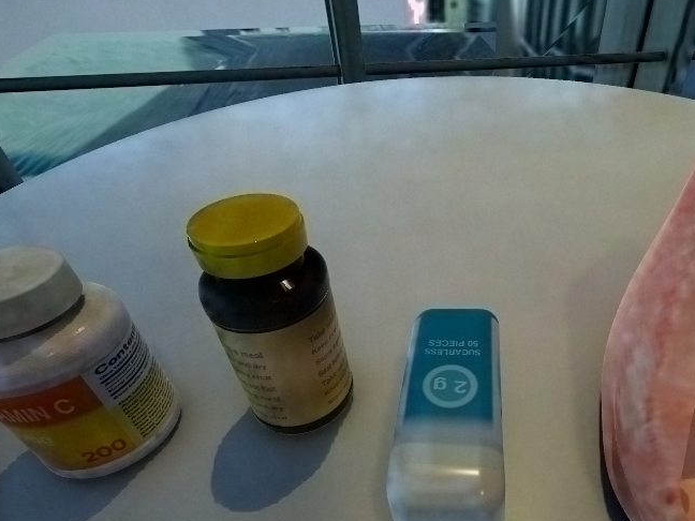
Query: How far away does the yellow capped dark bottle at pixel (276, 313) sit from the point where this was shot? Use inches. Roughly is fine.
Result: 7 in.
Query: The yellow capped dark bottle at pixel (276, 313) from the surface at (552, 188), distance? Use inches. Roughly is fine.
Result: 13 in.
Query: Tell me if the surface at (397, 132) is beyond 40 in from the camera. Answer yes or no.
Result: No.
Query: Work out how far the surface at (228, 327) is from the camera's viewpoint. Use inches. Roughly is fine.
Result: 8 in.
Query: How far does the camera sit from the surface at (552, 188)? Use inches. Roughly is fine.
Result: 16 in.
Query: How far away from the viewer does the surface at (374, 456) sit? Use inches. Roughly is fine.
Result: 8 in.
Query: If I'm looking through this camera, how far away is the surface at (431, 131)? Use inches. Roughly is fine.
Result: 22 in.
